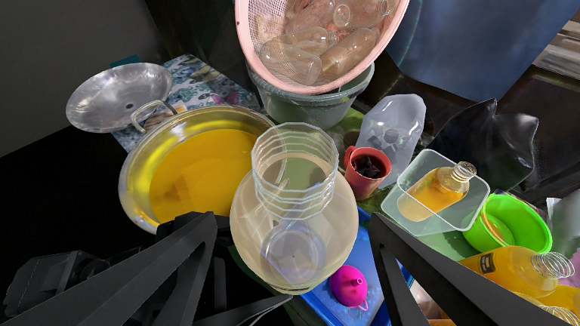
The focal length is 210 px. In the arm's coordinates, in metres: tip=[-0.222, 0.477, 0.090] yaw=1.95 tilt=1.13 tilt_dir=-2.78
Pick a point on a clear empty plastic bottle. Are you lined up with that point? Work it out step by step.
Clear empty plastic bottle: at (307, 69)
Going straight down, the gripper lands at: (289, 258)
Error right in the picture ≈ 0.031 m
Error up in the picture ≈ 0.357 m
Picture right, in the arm's axes = (cos(yaw), sin(yaw)) = (cos(1.95), sin(1.95)) = (-0.370, 0.929)
Picture up, in the arm's axes = (-sin(yaw), cos(yaw)) = (-0.929, -0.370)
Move = error right × picture right + error up × picture up = 0.031 × (-0.370, 0.929) + 0.357 × (-0.929, -0.370) = (-0.343, -0.103) m
New position = tip + move = (-0.222, 0.477) + (-0.343, -0.103) = (-0.565, 0.374) m
Distance to move = √((-0.343)² + (-0.103)²) = 0.358 m
Lined up (within 0.02 m)? 0.358 ≥ 0.02, so no
